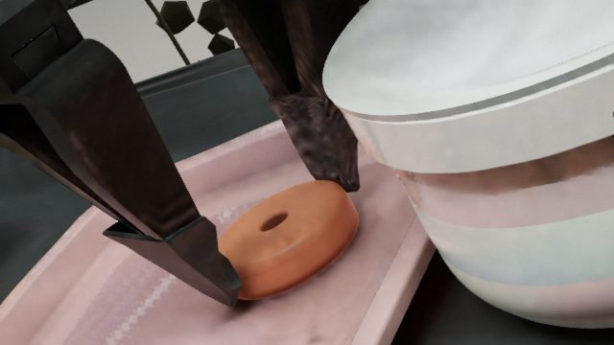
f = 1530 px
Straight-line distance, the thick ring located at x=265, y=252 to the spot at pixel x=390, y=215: 0.03 meters.
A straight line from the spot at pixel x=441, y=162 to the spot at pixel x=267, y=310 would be 0.10 meters long.
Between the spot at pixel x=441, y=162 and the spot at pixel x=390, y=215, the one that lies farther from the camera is the spot at pixel x=390, y=215.
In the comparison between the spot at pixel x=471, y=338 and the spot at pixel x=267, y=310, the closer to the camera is the spot at pixel x=471, y=338.
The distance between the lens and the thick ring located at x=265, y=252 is 0.35 meters.
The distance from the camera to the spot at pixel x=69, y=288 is 0.43 meters.
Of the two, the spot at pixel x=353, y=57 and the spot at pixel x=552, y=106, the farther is the spot at pixel x=353, y=57.
